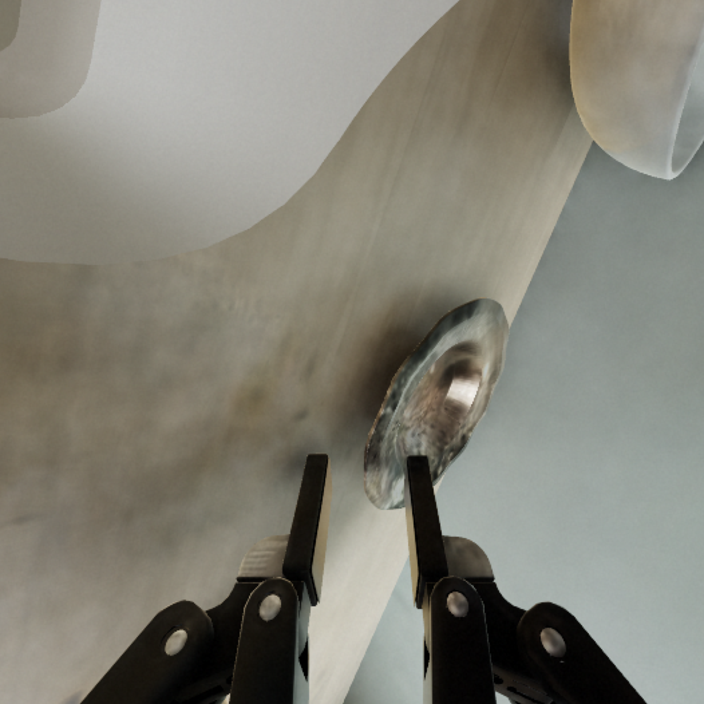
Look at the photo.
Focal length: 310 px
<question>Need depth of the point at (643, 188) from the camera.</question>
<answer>approximately 0.161 m</answer>
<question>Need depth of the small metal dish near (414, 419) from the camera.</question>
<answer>approximately 0.157 m</answer>
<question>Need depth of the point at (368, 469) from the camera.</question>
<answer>approximately 0.110 m</answer>
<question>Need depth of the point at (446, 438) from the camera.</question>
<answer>approximately 0.164 m</answer>
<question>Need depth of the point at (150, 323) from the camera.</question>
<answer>approximately 0.067 m</answer>
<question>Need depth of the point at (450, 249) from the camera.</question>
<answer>approximately 0.124 m</answer>
